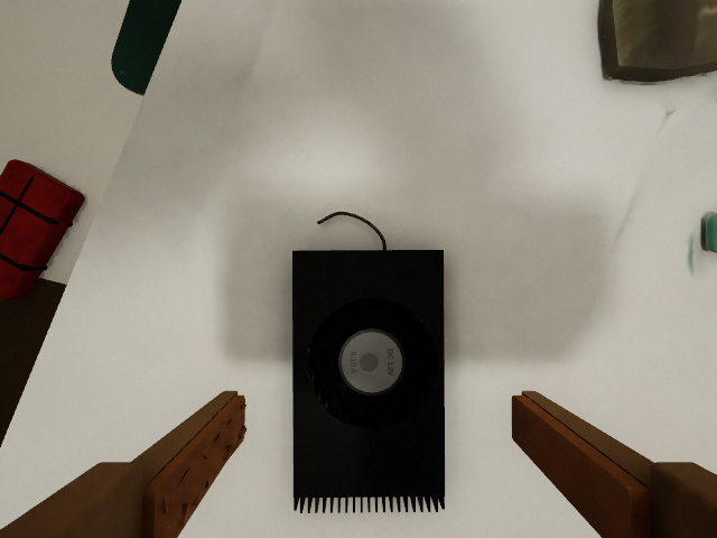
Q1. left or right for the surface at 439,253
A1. Right

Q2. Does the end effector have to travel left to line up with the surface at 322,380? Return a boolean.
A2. True

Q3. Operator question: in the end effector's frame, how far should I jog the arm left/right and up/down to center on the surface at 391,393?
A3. Right: 1 centimetre and down: 1 centimetre

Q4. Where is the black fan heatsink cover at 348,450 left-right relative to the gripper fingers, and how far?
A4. Left: 1 centimetre

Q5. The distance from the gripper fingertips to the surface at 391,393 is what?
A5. About 4 centimetres

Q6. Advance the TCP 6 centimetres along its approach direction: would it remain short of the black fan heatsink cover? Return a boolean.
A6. False

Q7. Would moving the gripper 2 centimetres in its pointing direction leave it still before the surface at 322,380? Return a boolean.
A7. True

